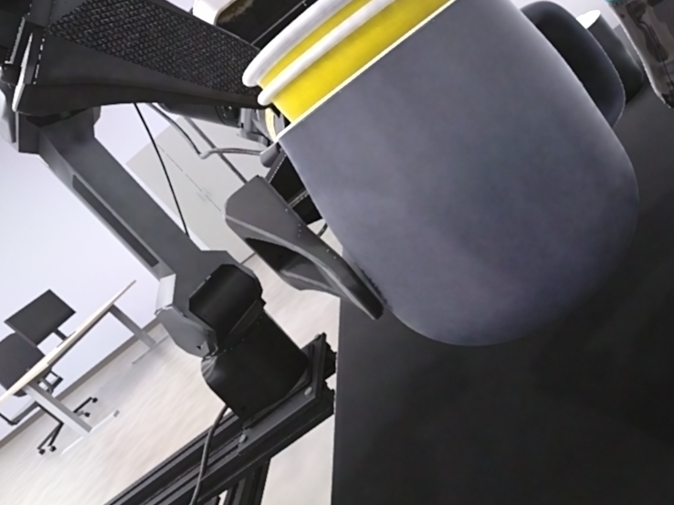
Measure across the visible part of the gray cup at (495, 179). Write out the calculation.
Real size ≈ 8.0 cm
Opposite edges: (394, 43), (586, 300)
Size in the image = √((586 - 394)² + (300 - 43)²) = 321 px
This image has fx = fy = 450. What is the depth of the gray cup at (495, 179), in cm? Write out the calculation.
Depth = focal length × real size / size in the image = 450 × 8.0 / 321 = 11.2 cm
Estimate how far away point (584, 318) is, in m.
0.278
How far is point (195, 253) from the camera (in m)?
0.490
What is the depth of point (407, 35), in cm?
10.2
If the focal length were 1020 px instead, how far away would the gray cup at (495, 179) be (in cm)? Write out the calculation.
Depth = focal length × real size / size in the image = 1020 × 8.0 / 321 = 25.4 cm
